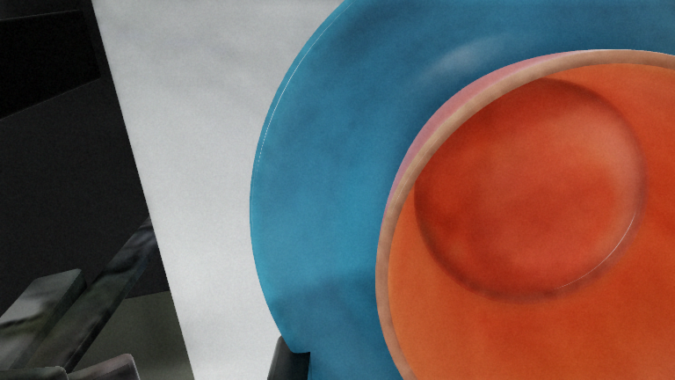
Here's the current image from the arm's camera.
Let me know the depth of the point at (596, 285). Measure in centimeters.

approximately 14 centimeters

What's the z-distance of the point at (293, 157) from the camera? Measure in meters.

approximately 0.14 meters

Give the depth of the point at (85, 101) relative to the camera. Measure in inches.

approximately 32 inches

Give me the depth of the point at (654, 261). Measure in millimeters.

approximately 137 millimeters

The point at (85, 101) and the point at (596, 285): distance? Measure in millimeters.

approximately 740 millimeters

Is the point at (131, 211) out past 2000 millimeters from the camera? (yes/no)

no

